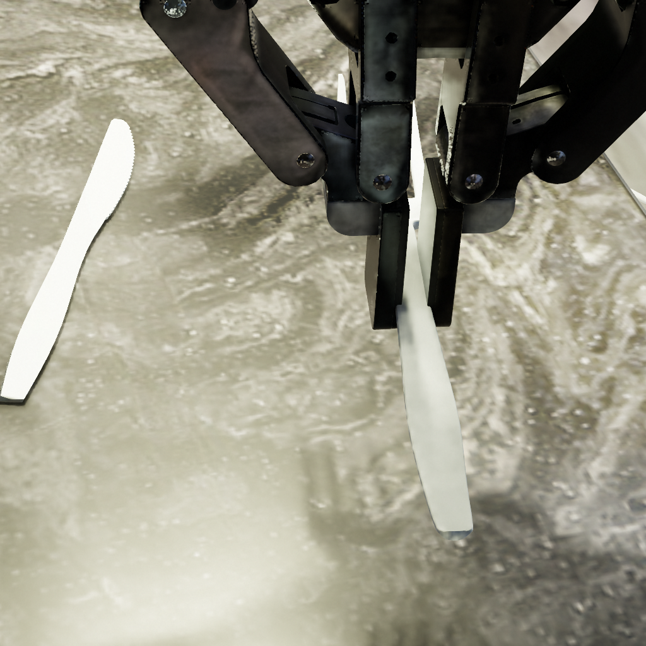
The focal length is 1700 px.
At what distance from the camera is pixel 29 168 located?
2.152ft

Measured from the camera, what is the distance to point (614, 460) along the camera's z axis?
0.525 m

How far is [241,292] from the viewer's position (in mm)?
593

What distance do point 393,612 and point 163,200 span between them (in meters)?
0.224

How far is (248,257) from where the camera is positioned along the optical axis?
610 mm

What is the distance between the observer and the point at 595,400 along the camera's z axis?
548mm

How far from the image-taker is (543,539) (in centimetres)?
49.7

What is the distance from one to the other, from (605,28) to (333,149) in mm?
66

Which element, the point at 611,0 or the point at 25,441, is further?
the point at 25,441

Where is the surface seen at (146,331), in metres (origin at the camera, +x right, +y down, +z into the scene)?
(-0.060, 0.003, 0.574)

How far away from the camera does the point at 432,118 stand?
2.267 feet

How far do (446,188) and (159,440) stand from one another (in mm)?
171

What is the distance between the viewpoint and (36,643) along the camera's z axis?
18.18 inches

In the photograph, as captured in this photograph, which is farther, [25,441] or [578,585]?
[25,441]

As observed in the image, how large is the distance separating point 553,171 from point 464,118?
2.6 centimetres

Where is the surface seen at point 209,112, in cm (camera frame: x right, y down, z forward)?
(-4.6, -8.6, 69.2)

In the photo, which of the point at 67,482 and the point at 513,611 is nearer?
the point at 513,611
